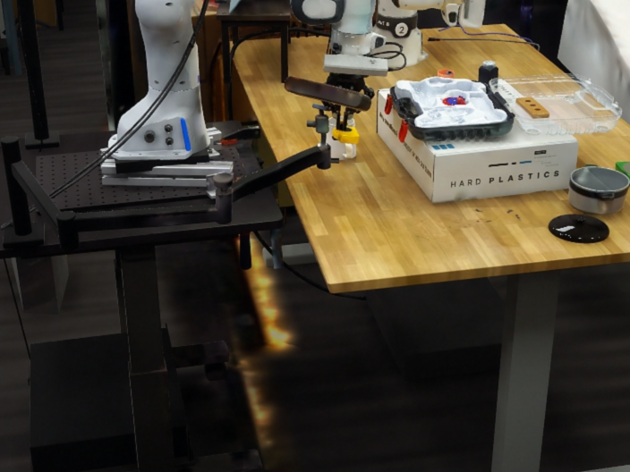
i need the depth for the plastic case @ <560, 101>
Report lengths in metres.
2.56

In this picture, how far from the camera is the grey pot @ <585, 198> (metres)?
2.26

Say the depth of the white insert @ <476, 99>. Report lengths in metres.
2.44

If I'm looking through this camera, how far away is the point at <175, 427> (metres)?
2.50

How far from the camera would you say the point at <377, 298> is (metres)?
3.22

